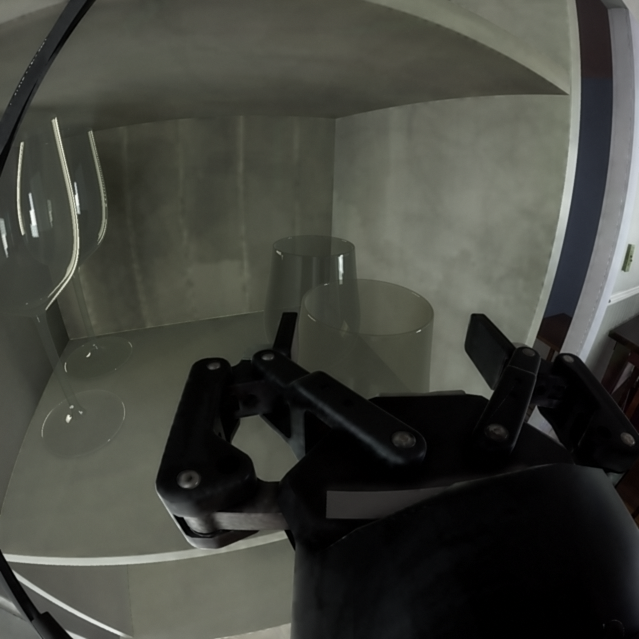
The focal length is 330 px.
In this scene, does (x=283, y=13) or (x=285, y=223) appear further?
(x=285, y=223)

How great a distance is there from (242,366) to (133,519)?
0.463ft

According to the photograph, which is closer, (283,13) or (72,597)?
(283,13)

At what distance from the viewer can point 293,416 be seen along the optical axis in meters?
0.10

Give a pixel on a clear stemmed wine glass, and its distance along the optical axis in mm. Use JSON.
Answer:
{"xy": [39, 212], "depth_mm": 127}

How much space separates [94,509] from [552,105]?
1.145 feet

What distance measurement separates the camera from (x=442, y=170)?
0.657ft

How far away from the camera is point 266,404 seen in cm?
11.4

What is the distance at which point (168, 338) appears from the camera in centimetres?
34.5

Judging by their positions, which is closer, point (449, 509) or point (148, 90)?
point (449, 509)

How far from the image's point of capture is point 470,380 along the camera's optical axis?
208 mm

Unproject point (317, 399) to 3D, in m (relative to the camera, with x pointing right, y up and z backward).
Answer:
(0.000, -0.021, -0.086)

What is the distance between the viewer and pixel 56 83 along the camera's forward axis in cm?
8.8

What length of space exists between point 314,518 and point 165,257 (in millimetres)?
344

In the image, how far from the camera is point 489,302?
0.18 m

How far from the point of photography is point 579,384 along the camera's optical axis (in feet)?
0.30

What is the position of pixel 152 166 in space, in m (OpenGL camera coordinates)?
(-0.175, 0.159, -0.288)

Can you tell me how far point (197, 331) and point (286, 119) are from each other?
0.26 m
